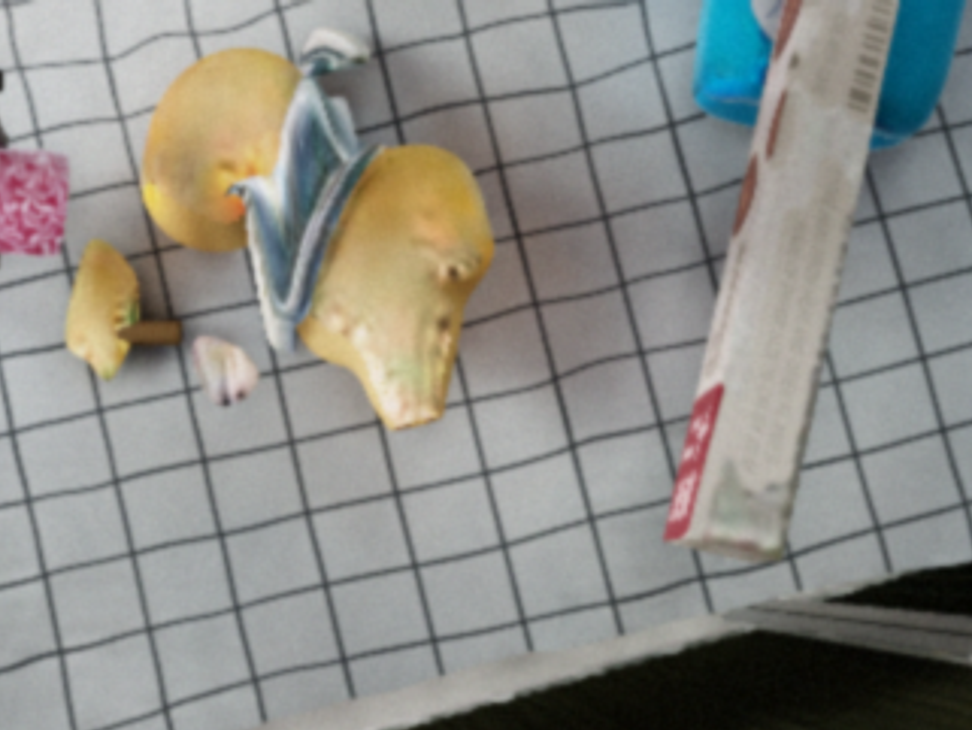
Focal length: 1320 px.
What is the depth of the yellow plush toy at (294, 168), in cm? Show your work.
Physical size ≈ 18.5 cm
Opposite edges: (194, 63), (457, 340)
Size in the image = √((457 − 194)² + (340 − 63)²) = 382 px
Depth = focal length × physical size / size in the image = 1320 × 18.5 / 382 = 63.9 cm
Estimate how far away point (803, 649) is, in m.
1.041
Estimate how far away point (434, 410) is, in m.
0.623
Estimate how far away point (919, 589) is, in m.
1.113
